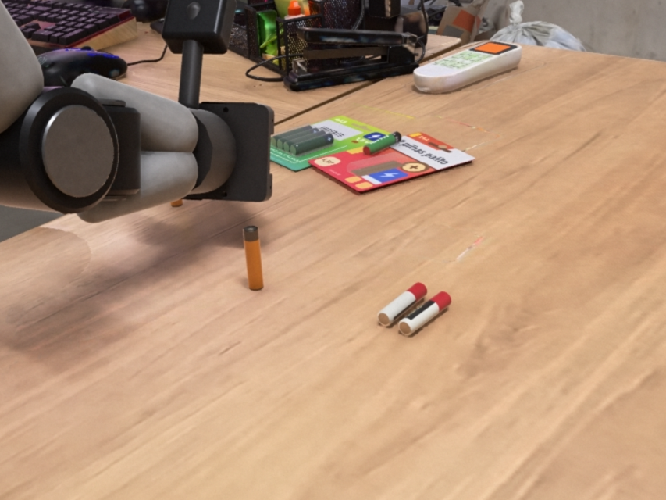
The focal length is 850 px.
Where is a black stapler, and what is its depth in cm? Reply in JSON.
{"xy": [401, 55], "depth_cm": 96.2}
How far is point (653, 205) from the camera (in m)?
0.645
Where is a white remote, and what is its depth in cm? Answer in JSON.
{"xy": [493, 63], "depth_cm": 93.1}
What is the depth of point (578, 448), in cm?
41.9
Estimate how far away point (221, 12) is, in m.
0.560
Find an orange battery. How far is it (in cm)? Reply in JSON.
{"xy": [254, 281], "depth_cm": 56.7}
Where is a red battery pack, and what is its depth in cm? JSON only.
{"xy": [375, 173], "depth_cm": 72.1}
